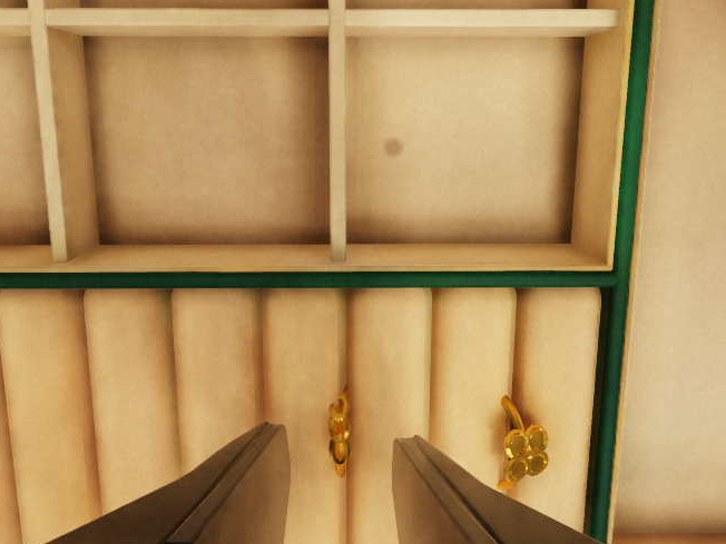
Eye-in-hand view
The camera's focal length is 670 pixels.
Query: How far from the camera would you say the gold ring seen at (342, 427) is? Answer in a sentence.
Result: From the viewpoint of this photo, the gold ring seen at (342, 427) is 0.123m away.
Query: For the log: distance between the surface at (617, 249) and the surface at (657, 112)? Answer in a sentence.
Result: Measured point to point, the surface at (617, 249) and the surface at (657, 112) are 0.033m apart.
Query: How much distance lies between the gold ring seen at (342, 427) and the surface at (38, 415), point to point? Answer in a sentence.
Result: A string stretched from the gold ring seen at (342, 427) to the surface at (38, 415) would measure 0.055m.
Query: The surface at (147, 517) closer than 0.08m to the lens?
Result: yes
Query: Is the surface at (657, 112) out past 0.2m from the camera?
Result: no
